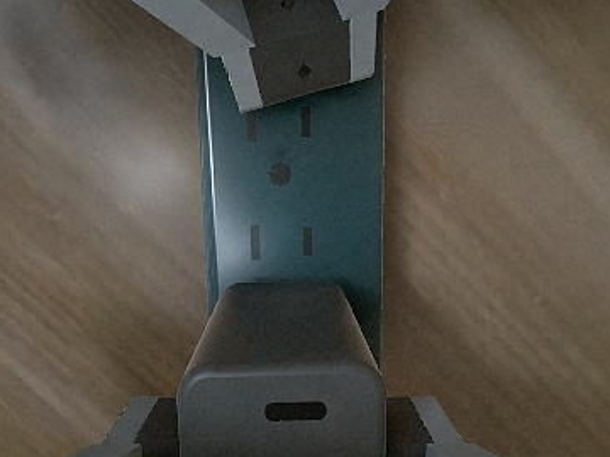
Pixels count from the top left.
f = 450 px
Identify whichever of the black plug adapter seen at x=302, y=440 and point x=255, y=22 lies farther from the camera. Point x=255, y=22 is farther.
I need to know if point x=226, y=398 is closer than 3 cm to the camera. no
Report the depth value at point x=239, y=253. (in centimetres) Somewhere near 10.9 cm.
